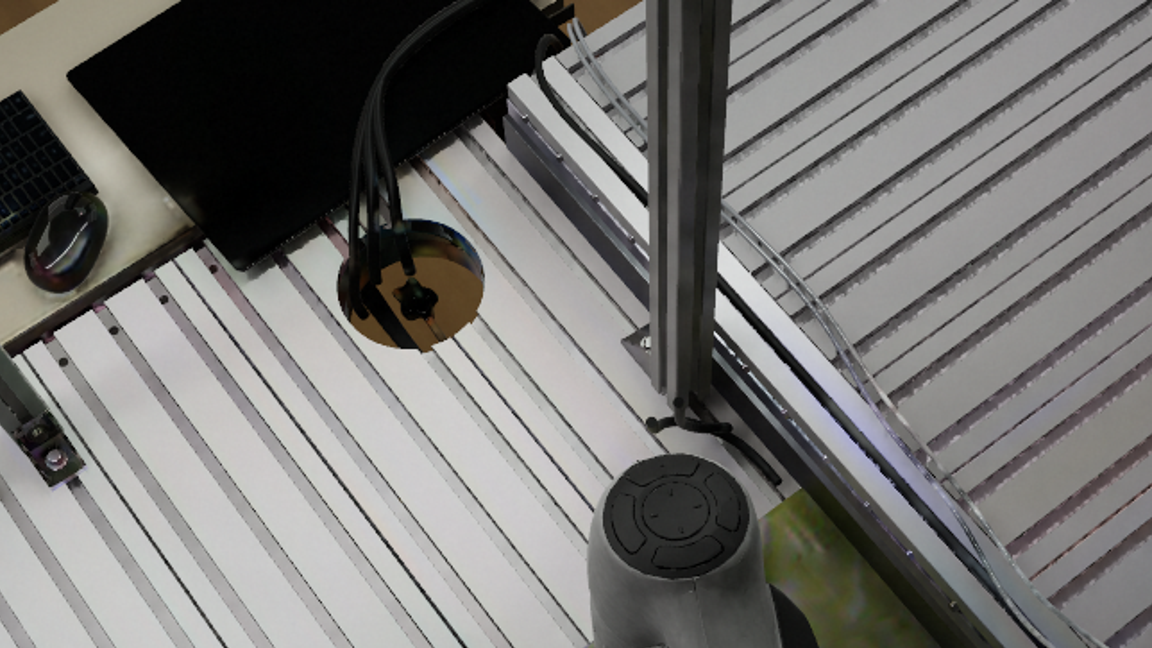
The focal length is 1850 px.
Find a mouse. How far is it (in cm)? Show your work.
Location: (61, 222)
Edges: (41, 289), (89, 193)
Apparent span = sqrt((89 - 41)^2 + (289 - 193)^2) = 107 px
True span: about 7.7 cm
Distance from the camera = focal length * true span / apparent span = 1850 * 7.7 / 107 = 133.1 cm
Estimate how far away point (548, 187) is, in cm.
129.6
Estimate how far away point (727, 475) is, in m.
0.880
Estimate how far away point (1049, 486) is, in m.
1.132
